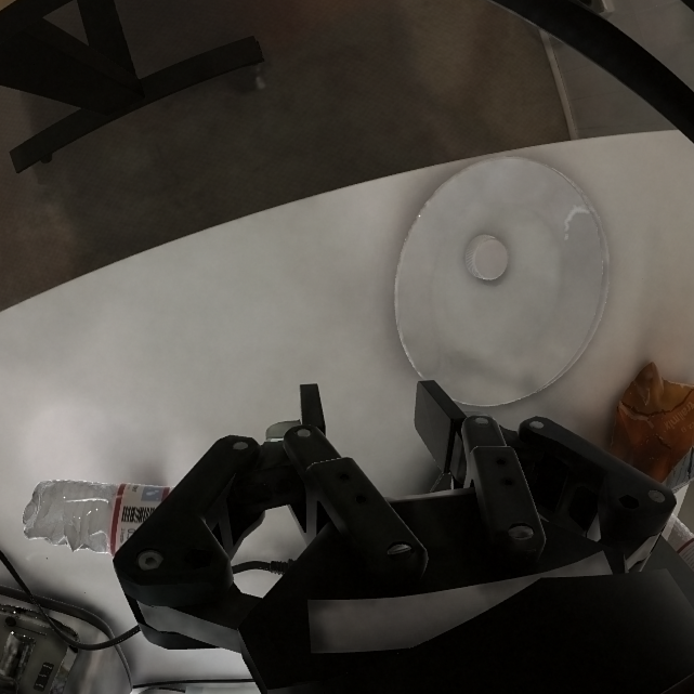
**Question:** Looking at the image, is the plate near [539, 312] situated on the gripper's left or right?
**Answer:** right

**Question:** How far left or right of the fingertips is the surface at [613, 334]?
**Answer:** right by 247 mm

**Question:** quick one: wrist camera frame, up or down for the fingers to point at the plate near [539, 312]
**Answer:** up

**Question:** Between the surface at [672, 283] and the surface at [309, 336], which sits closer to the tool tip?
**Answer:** the surface at [309, 336]

